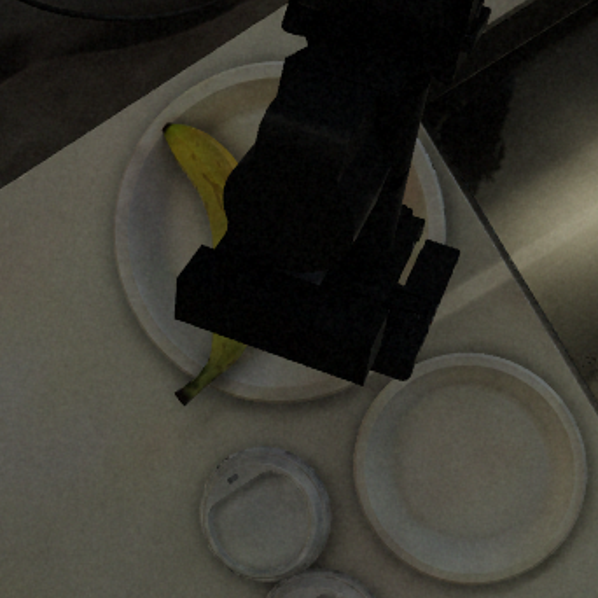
Prompt: The white cup lid near [254, 511] — depth (m)? Answer in a sentence.
Response: The depth of the white cup lid near [254, 511] is 0.730 m.

Prompt: From where this photo was taken, how far away is the white empty plate near [490, 436] (m)? Answer in a sentence.
Response: The estimated depth of the white empty plate near [490, 436] from the camera is 0.702 m.

Prompt: How far is the surface at [315, 53] from where the picture was taken (m)? Answer in a sentence.
Response: Along the camera's viewing axis, the surface at [315, 53] is 0.434 m out.

Prompt: How far away from the viewer does the surface at [247, 341] sit (m)? Answer in a sentence.
Response: Measured from the camera, the surface at [247, 341] is 0.470 m away.

Prompt: The white empty plate near [490, 436] and the white cup lid near [254, 511]: distance (m)? Answer in a sentence.
Response: In the real scene, the white empty plate near [490, 436] and the white cup lid near [254, 511] are separated by 0.168 m, point to point.

Prompt: I want to know how far the surface at [313, 563] is from the camera. Measure in m. Answer in a sentence.
Response: The estimated depth of the surface at [313, 563] from the camera is 0.737 m.

Prompt: I'd like the distance from the camera to the surface at [270, 331]. Measure in m. Answer in a sentence.
Response: The surface at [270, 331] has a depth from the camera of 0.460 m.

Prompt: Which object has the greater depth, the surface at [458, 431] or the surface at [336, 147]? Answer in a sentence.
Response: Of the surface at [458, 431] and the surface at [336, 147], the camera is farther from the surface at [458, 431].

